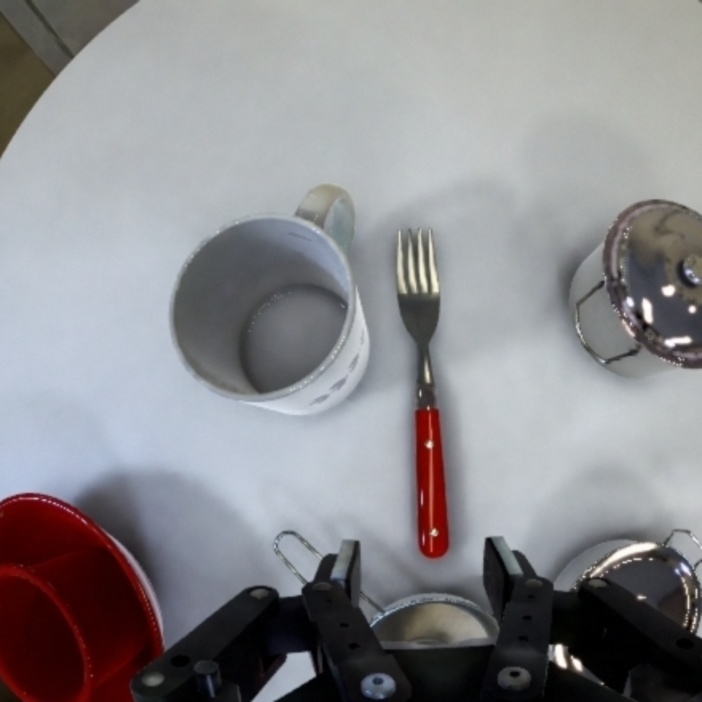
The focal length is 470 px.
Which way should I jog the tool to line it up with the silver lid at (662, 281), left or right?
I'm going with right.
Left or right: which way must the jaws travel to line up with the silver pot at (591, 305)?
Right, as far as I can tell.
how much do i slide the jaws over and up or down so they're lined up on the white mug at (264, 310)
I'd say 91 mm to the left and 106 mm up.
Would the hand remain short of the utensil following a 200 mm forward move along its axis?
no
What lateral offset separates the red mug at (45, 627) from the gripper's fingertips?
It's 245 mm to the left.
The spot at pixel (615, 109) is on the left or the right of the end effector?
Right, no doubt.
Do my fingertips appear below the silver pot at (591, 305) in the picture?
Yes.
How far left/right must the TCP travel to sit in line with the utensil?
Maybe 6 mm to the right.
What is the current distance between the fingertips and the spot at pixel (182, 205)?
Roughly 277 mm.
